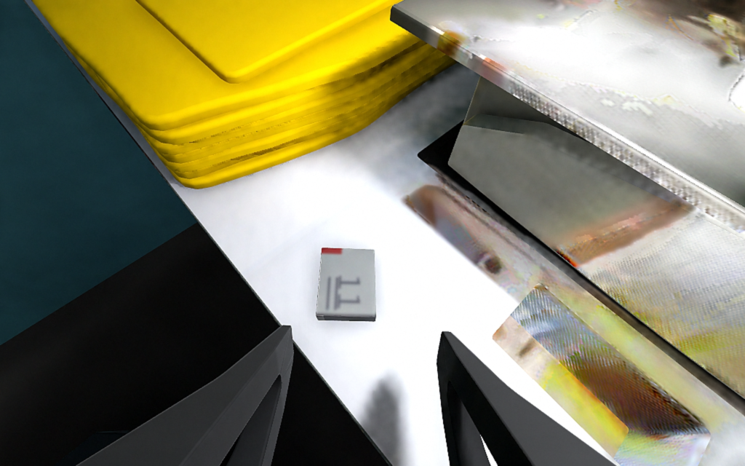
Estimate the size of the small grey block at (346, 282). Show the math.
Physical size ≈ 3.4 cm
Opposite edges: (345, 320), (348, 248)
Size in the image = √((348 − 345)² + (320 − 248)²) = 72 px
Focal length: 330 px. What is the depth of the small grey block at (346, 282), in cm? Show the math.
Depth = focal length × physical size ÷ size in the image = 330 × 3.4 ÷ 72 = 15.6 cm
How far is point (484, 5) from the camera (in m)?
0.113
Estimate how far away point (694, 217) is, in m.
0.110
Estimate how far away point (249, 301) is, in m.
0.874
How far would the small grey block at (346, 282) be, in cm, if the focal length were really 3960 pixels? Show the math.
Depth = focal length × physical size ÷ size in the image = 3960 × 3.4 ÷ 72 = 187.0 cm
